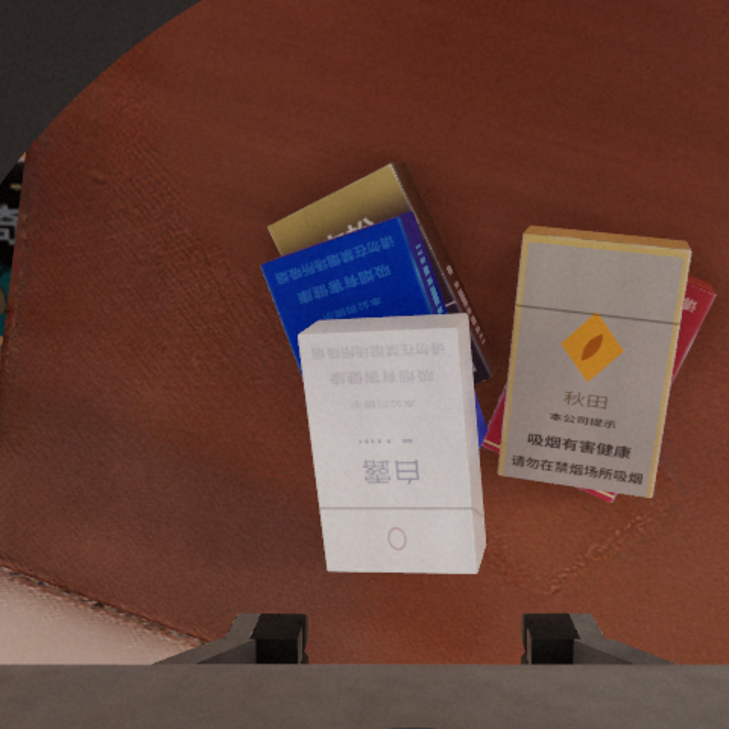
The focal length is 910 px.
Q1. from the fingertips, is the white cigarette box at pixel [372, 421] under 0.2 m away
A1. Yes

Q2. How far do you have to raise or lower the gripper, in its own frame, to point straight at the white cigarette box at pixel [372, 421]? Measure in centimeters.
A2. Move the gripper 3.1 cm up.

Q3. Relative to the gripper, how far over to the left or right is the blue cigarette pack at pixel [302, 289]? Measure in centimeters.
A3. Around 4.0 cm to the left.

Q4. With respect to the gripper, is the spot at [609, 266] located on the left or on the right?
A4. Right, no doubt.

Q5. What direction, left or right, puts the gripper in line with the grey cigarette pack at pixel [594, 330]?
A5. Pretty sure it's right.

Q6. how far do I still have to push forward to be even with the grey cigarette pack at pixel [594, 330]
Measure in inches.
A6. Still 4.7 in.

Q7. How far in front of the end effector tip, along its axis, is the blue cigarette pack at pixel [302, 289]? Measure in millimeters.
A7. Approximately 138 mm.

